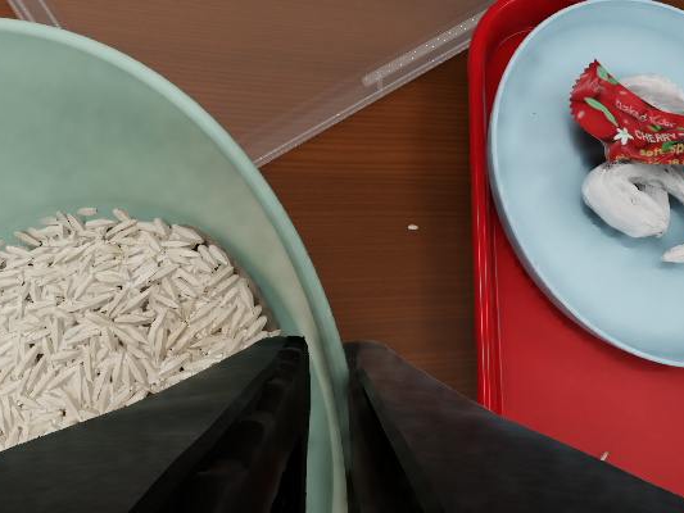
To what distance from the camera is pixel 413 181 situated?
0.27 m

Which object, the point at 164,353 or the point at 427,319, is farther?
the point at 427,319

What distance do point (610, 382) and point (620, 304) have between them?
0.122 feet

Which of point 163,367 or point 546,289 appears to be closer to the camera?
point 163,367

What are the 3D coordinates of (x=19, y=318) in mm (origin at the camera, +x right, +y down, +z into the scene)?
(-59, 11, 103)

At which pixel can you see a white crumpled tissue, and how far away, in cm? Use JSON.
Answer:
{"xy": [630, 217], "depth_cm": 26.0}

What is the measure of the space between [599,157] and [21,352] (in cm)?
27.4

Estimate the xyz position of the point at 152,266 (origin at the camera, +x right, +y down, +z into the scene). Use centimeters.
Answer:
(-3.3, 0.2, 9.9)

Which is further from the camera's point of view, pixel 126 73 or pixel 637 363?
pixel 637 363

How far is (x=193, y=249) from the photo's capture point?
104 millimetres

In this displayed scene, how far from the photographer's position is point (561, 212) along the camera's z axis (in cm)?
27.6

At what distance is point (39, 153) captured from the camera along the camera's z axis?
0.310 ft

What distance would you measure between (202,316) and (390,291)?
0.17m

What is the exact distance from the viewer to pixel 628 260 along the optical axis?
0.915ft

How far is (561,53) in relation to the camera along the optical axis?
0.30 metres

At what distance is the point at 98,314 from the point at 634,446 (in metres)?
0.25

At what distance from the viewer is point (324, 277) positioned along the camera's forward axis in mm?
247

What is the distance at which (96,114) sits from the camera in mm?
80

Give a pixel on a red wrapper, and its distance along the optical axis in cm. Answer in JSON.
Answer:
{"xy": [682, 137], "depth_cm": 26.4}
